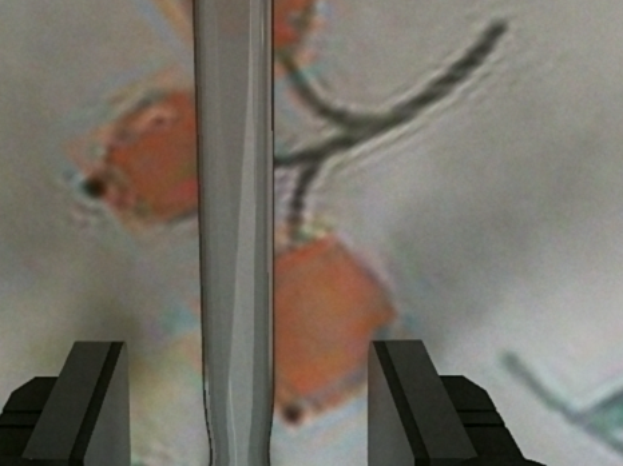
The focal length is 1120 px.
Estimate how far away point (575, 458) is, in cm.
17.2
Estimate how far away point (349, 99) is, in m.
0.165
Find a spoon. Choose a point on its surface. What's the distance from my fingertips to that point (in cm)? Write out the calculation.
Where the fingertips would meet: pixel (248, 427), depth ~ 14.8 cm
Spoon: pixel (225, 43), depth ~ 16.1 cm
Forward = object depth - fingertip depth = 16.1 - 14.8 = 1.3 cm
Right of the fingertips ~ -0.3 cm
Down from the fingertips ~ -5.1 cm
Distance = sqrt(forward**2 + right**2 + down**2) = sqrt(1.3**2 + (-0.3)**2 + (-5.1)**2) = 5.3 cm
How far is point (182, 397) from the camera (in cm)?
17.2
